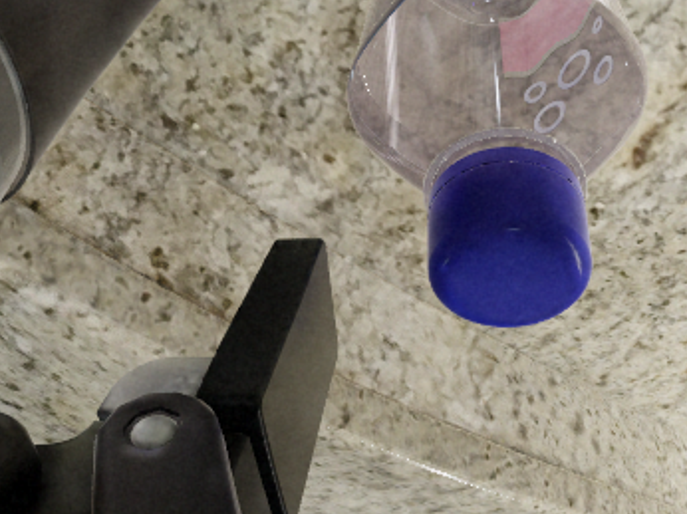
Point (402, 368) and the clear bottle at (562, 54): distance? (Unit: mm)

Approx. 265 mm

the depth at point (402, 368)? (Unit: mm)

Approx. 363 mm

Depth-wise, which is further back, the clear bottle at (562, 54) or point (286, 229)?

Point (286, 229)

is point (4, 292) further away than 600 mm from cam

No

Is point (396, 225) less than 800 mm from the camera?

Yes

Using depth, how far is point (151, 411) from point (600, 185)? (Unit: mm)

Approx. 302 mm

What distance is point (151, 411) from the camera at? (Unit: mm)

Approx. 58 mm

